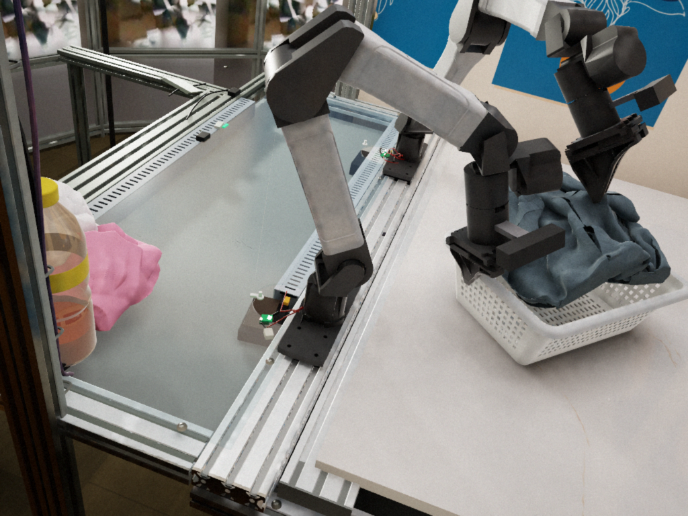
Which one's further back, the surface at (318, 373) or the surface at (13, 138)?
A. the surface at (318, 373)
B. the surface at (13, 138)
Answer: A. the surface at (318, 373)
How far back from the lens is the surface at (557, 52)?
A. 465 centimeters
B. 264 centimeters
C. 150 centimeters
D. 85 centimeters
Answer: D. 85 centimeters
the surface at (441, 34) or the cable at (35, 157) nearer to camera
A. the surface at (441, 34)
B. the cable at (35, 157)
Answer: B. the cable at (35, 157)
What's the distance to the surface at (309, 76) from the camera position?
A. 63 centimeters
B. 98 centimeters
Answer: A. 63 centimeters
